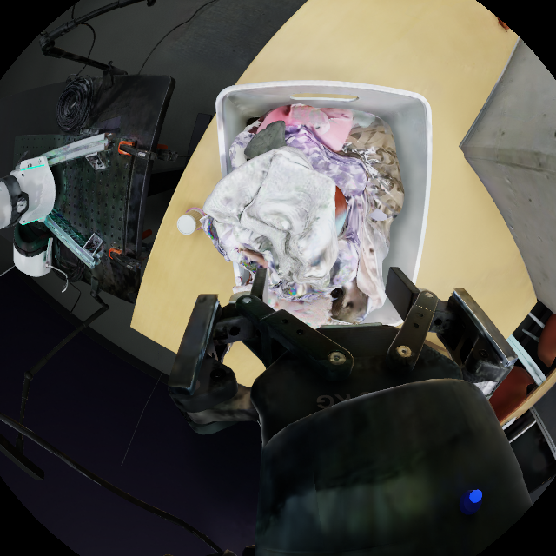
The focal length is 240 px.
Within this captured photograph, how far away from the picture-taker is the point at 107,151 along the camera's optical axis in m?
0.384

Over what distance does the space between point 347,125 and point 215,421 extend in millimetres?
396

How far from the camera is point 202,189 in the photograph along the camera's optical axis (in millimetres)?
443

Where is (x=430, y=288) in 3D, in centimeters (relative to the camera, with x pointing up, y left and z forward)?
(-2.9, -40.4, 53.3)

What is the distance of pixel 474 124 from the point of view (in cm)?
33.1

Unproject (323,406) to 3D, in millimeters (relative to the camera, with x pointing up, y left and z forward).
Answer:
(-39, -14, 63)

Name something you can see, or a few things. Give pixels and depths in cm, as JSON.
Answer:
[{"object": "white headset", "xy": [34, 262], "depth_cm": 43.0}, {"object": "grey white cloth", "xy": [266, 206], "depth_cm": 23.2}]

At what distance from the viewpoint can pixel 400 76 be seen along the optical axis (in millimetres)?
307

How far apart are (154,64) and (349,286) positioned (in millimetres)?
1502

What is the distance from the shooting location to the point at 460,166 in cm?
38.2

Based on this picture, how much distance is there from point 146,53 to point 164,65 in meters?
0.186

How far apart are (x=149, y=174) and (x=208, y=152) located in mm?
157

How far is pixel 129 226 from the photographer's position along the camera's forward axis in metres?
0.482

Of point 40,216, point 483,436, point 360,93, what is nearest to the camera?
point 483,436

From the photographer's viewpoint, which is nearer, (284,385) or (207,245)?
(284,385)

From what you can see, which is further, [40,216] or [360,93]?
[40,216]

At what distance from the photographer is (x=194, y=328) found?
9.1 centimetres

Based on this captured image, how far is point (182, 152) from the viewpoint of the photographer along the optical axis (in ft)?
3.447
